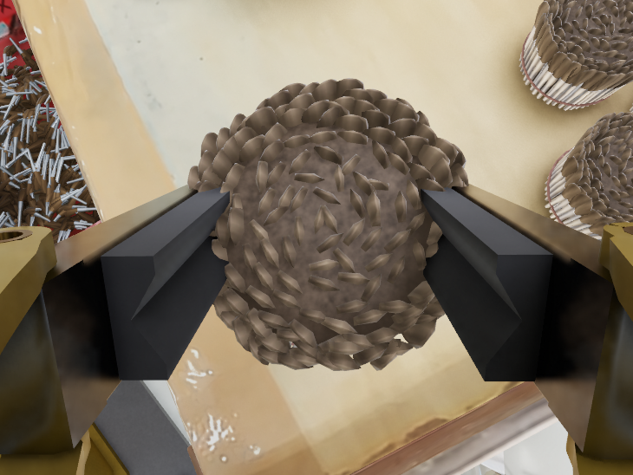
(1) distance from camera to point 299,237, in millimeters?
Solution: Approx. 108 millimeters
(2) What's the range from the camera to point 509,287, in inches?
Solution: Approx. 2.5 inches
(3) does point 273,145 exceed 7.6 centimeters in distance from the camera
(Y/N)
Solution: Y
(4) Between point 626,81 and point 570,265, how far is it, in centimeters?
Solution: Approx. 26.2 centimeters
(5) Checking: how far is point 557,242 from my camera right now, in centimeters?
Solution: Approx. 6.4 centimeters
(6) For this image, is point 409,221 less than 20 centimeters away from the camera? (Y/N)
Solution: Y
